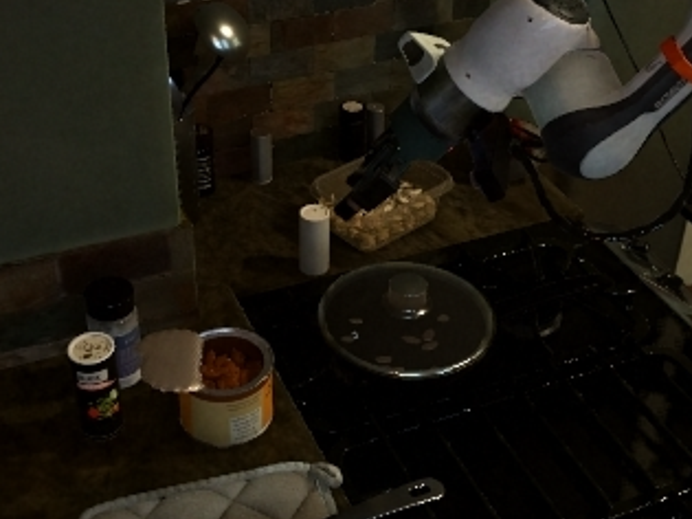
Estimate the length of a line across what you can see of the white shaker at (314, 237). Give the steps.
Actual size ≈ 9.5 cm
Endpoints: (314, 204), (314, 274)
Size in the image = 274 − 204 = 70 px
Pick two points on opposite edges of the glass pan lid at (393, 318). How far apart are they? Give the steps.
Actual size ≈ 19.6 cm
Endpoints: (318, 318), (493, 318)
Size in the image = 493 − 318 = 175 px
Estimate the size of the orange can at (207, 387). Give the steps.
Actual size ≈ 10.5 cm
Endpoints: (151, 387), (272, 387)
Size in the image = 272 − 151 = 121 px
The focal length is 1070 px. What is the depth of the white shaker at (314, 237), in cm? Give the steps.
Depth = focal length × actual size / size in the image = 1070 × 9.5 / 70 = 145.2 cm
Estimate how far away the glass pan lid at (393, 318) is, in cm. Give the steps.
Depth = focal length × actual size / size in the image = 1070 × 19.6 / 175 = 119.8 cm
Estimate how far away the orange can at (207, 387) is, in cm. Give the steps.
Depth = focal length × actual size / size in the image = 1070 × 10.5 / 121 = 92.9 cm
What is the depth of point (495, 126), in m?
1.18
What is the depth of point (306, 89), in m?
1.60
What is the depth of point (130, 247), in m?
1.00
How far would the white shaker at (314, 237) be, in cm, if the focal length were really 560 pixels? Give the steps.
Depth = focal length × actual size / size in the image = 560 × 9.5 / 70 = 76.0 cm
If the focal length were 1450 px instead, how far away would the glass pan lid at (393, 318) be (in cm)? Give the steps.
Depth = focal length × actual size / size in the image = 1450 × 19.6 / 175 = 162.4 cm
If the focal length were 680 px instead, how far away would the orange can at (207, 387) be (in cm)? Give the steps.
Depth = focal length × actual size / size in the image = 680 × 10.5 / 121 = 59.0 cm
